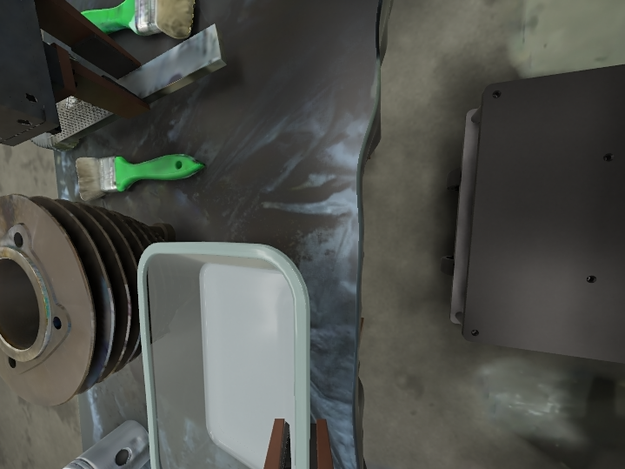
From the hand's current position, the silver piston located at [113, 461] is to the left.
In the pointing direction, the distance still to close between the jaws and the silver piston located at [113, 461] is 4.0 inches.
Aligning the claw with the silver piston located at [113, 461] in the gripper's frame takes 8.2 inches to the left and 7.0 inches down.
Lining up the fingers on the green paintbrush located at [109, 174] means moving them 8.3 inches to the left and 4.8 inches up.
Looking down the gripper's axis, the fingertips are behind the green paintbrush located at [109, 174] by 7.4 inches.
